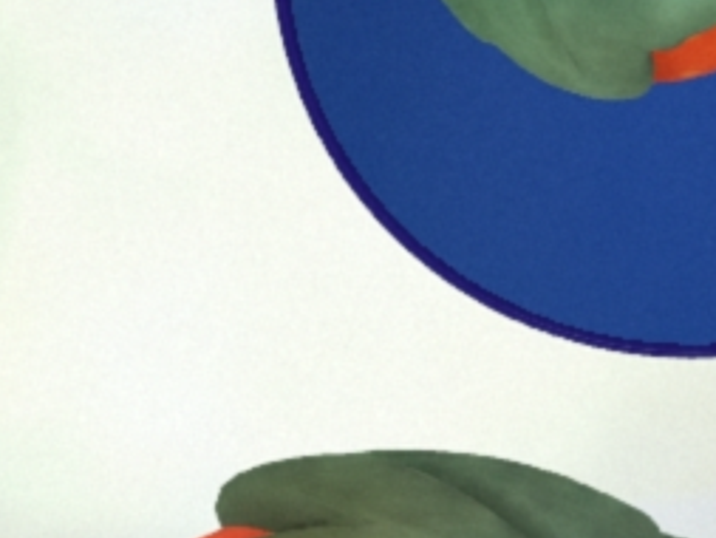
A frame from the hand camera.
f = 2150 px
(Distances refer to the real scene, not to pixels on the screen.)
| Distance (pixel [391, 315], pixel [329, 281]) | 1.0 cm. |
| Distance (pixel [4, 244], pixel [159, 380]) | 2.8 cm. |
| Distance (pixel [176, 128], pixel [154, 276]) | 2.0 cm. |
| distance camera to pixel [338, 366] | 28.8 cm. |
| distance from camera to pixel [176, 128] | 27.6 cm. |
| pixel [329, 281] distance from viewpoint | 28.4 cm. |
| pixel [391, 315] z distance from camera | 28.5 cm. |
